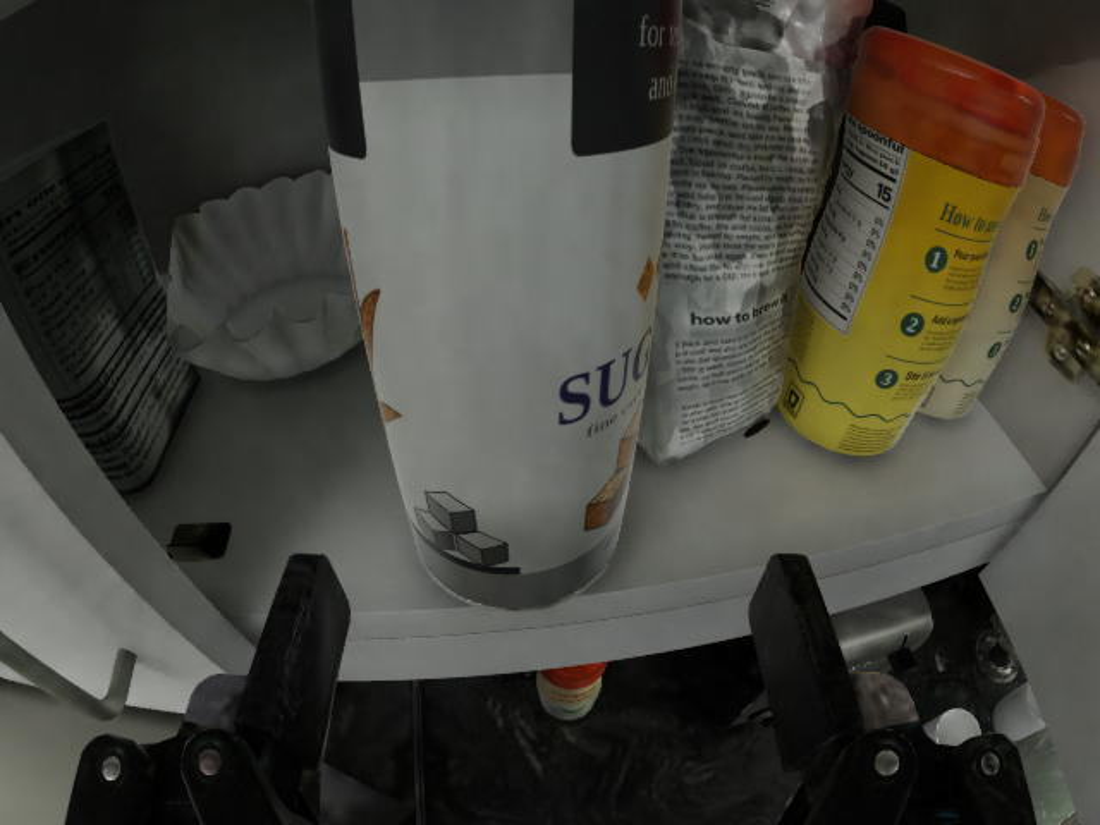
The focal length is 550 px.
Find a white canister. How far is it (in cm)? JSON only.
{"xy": [526, 306], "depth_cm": 9.9}
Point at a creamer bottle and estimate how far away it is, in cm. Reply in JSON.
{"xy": [571, 703], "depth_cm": 55.3}
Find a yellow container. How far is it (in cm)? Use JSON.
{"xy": [894, 201], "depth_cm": 15.1}
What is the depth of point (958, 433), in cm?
23.7
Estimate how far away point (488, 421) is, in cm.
11.7
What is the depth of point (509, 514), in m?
0.14
